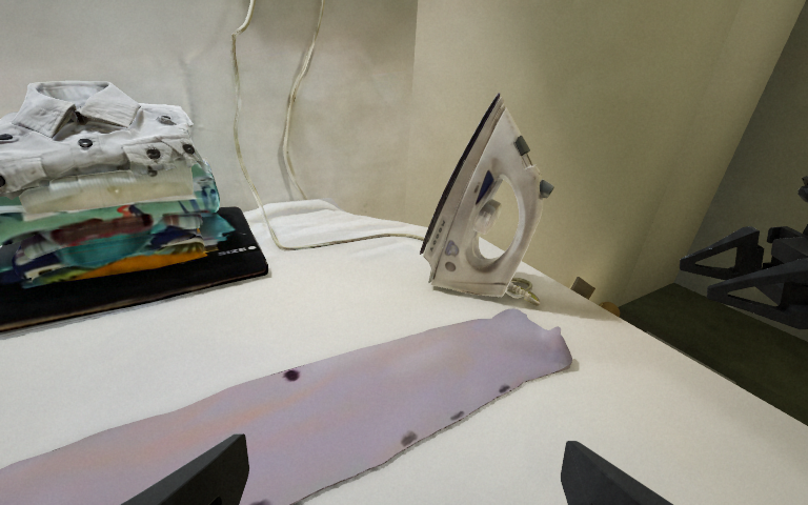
Should the gripper go up or down in the onboard camera view so it's aimed squarely at the white steam iron at pixel column 471, row 210? Answer in JSON.
=> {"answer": "up"}
Moving forward 45 cm along where it's aimed, does the hand stay short of the spot at pixel column 643, row 345? Answer in JSON.
=> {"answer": false}
Should you shift left or right to be lined up with the white steam iron at pixel column 471, row 210? Answer in JSON.
=> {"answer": "right"}
What's the forward offset of the white steam iron at pixel column 471, row 210 from the fingertips along the tool axis, in centimetres? Roughly is fine. Answer in JSON.
=> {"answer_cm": 36}
What is the forward (approach-axis) distance from the jaw tips to the spot at pixel column 604, row 335, in centimetres? Roughly is fine. Answer in JSON.
=> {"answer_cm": 32}
What side-to-side motion aligns the claw with the spot at pixel column 643, row 345, in centimetres? Roughly is fine. Answer in JSON. Count right as positive.
=> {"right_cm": 29}
Given the gripper's current pointing direction, how far ahead of the fingertips is the spot at pixel column 74, row 382, in centimetres? Roughly is fine. Answer in JSON.
=> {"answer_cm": 20}
